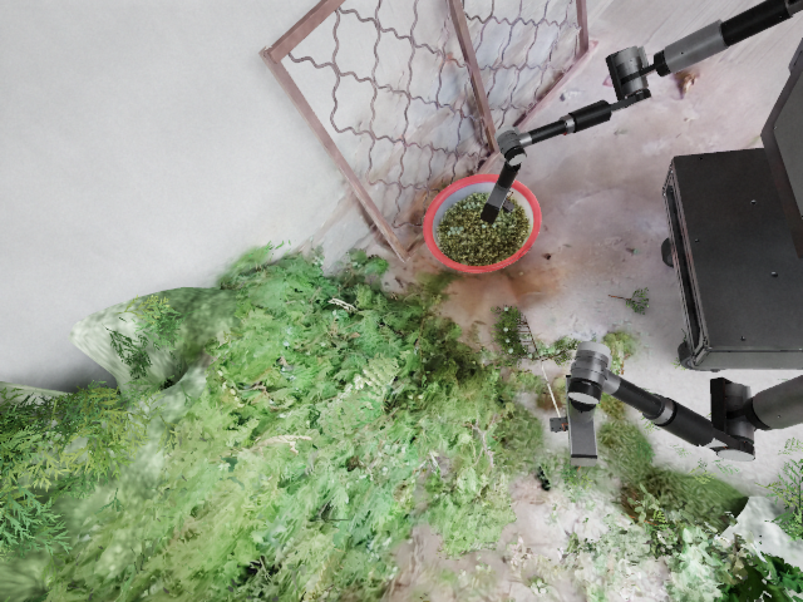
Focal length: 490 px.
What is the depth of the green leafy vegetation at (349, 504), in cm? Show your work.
Actual span ~ 22.3 cm
Opposite edges: (329, 541), (373, 464)
Apparent span = sqrt((373 - 329)**2 + (541 - 464)**2) = 89 px
Depth = focal length * actual span / apparent span = 490 * 22.3 / 89 = 122.8 cm
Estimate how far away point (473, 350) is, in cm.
149.3
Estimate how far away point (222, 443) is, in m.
1.090
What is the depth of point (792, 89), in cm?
86.2
